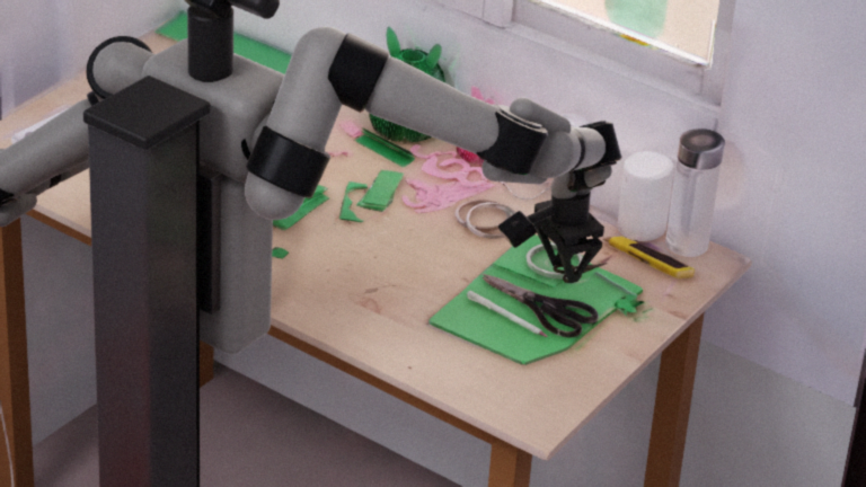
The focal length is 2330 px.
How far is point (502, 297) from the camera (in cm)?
349.4
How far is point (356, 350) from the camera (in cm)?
337.4
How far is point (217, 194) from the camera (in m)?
3.072
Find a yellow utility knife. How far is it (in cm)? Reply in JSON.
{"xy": [645, 257], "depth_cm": 359.4}
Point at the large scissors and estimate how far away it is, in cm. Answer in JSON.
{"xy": [548, 302], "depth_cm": 347.1}
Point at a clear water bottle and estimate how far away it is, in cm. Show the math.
Pixel: (692, 207)
Edges: (671, 206), (713, 212)
Size in pixels = √((713 − 671)² + (212 − 206)²) = 42 px
True size ≈ 6.6 cm
Distance = focal length × true size / size in pixels = 2330 × 6.6 / 42 = 366.1 cm
